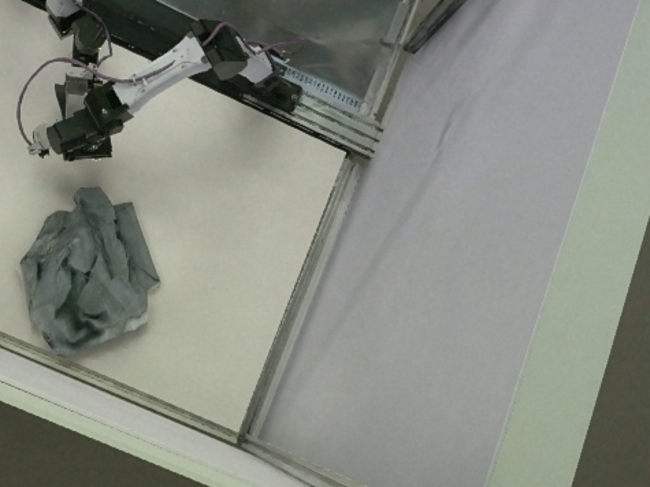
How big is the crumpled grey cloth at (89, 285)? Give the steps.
True size ≈ 31.0 cm
Edges: (63, 210), (109, 339)
Apparent size = √((109 - 63)² + (339 - 210)²) = 137 px
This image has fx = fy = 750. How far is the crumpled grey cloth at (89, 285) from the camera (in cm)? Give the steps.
Depth = focal length · true size / apparent size = 750 · 31.0 / 137 = 169.7 cm
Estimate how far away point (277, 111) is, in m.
1.819
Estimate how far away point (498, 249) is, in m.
0.934
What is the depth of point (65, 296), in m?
1.580
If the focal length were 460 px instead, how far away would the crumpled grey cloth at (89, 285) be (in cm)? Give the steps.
Depth = focal length · true size / apparent size = 460 · 31.0 / 137 = 104.1 cm
